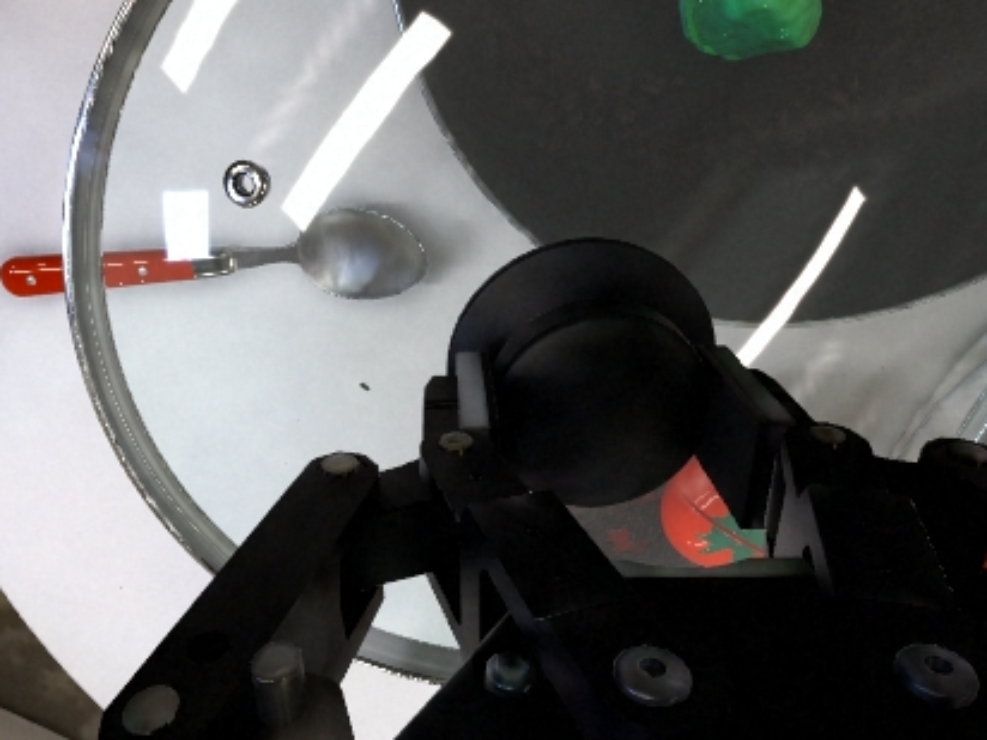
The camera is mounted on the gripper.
Which way is the spoon, left or right of the gripper jaws?
(1) left
(2) right
=> 1
Along the approach direction, how far is the spoon past the fingertips?
(1) 79.4 cm
(2) 37.1 cm
(3) 17.4 cm
(4) 8.1 cm
=> 3
